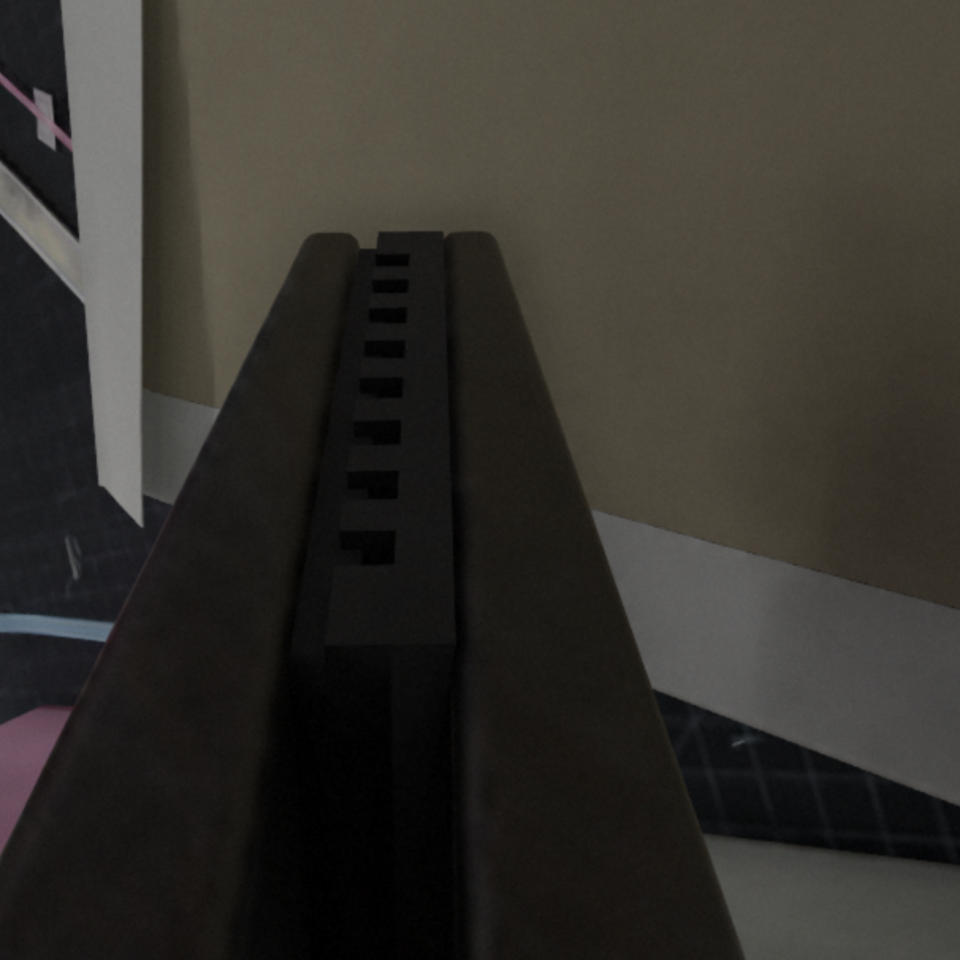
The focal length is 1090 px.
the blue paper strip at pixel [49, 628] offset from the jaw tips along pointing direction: 21.2 cm
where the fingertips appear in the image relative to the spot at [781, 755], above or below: above
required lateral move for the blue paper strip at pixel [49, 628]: left
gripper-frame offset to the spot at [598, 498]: 1.5 cm to the right / 1.4 cm down / 1.0 cm forward
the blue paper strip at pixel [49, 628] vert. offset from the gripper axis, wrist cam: 19.2 cm down
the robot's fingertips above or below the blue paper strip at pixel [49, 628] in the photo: above
